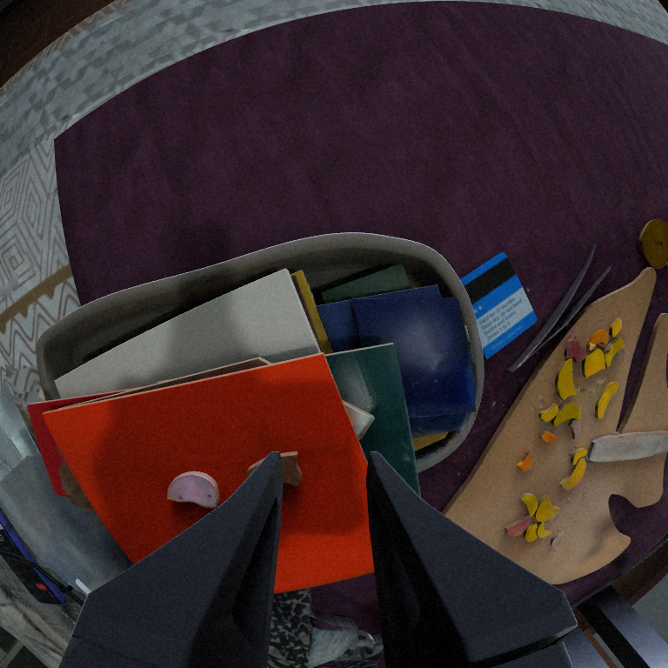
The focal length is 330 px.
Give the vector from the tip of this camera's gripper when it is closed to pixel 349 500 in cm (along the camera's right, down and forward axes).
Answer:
(1.0, 3.1, 3.3)

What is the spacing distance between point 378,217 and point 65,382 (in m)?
0.208

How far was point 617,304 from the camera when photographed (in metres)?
0.196

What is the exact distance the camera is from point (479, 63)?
0.600 ft

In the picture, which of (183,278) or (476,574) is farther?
(183,278)

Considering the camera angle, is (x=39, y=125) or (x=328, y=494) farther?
(x=39, y=125)

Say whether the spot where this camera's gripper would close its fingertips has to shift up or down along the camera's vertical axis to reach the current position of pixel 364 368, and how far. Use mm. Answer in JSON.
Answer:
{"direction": "up", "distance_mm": 29}

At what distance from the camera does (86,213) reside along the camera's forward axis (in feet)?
0.608

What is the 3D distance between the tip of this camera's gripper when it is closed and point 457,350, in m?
0.094

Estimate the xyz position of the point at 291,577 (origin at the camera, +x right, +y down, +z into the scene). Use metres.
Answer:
(-0.022, 0.127, 0.141)

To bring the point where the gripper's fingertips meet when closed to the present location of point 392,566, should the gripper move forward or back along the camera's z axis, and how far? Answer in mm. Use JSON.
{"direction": "back", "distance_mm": 27}

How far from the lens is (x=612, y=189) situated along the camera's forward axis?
0.194 m

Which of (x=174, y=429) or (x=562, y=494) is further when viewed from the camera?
(x=562, y=494)

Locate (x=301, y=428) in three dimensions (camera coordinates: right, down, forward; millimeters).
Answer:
(-13, 39, 132)

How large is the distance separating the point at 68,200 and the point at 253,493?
0.258 m

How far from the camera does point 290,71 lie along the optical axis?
0.595 feet

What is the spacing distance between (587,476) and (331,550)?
0.231 meters

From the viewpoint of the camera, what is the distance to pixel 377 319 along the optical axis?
0.519ft

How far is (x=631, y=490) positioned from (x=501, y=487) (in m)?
0.188

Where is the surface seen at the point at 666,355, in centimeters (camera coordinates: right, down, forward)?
(31.6, 2.0, 20.3)

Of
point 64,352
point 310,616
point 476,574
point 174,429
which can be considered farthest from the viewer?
point 310,616

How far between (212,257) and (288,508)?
5.83 inches

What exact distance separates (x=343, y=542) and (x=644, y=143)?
0.430m

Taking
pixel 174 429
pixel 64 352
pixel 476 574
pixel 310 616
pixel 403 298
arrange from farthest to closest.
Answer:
pixel 310 616 > pixel 64 352 > pixel 403 298 > pixel 174 429 > pixel 476 574

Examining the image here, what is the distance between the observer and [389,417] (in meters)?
0.143

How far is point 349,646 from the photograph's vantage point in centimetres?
19.4

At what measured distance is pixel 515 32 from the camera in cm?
17.9
